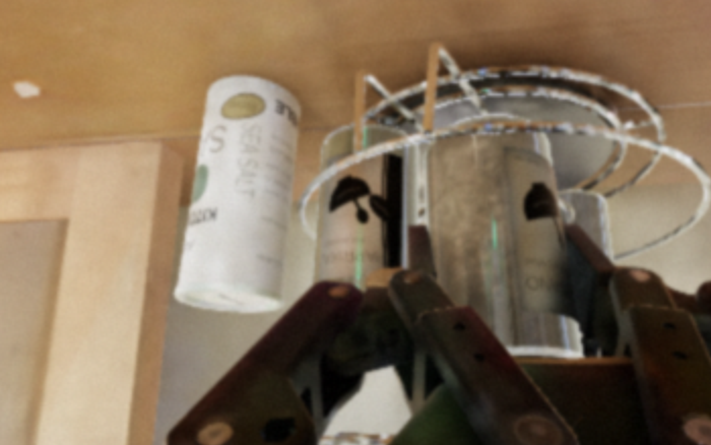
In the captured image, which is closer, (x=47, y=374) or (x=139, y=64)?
(x=139, y=64)

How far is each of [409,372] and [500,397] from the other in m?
0.050

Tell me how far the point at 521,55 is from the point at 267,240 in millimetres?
118

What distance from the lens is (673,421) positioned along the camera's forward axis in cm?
6.8

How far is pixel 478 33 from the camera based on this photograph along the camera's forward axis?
0.179 m

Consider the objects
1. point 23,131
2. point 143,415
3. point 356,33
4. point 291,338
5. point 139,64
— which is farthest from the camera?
point 23,131

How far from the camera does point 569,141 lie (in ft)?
0.713

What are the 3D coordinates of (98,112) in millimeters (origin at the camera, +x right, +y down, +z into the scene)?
(-118, -50, 244)

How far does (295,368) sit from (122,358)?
17.2cm

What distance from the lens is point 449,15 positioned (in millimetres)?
172

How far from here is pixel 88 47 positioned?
0.201 meters

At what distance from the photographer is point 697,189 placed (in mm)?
308

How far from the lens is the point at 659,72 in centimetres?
19.0

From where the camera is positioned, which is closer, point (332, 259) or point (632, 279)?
point (632, 279)

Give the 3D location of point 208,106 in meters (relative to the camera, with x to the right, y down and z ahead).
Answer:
(-0.060, -0.047, 0.213)

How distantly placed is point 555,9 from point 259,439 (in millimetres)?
160

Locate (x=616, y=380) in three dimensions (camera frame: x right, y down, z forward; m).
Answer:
(0.049, 0.029, 0.087)

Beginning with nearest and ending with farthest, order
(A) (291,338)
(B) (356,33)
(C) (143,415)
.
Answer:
1. (A) (291,338)
2. (B) (356,33)
3. (C) (143,415)

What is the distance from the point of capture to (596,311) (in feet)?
0.420

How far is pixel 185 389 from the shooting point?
1.100 feet

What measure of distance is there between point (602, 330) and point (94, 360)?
8.58 inches

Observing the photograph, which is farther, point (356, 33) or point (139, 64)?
point (139, 64)

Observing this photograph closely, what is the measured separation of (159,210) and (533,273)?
0.631 ft
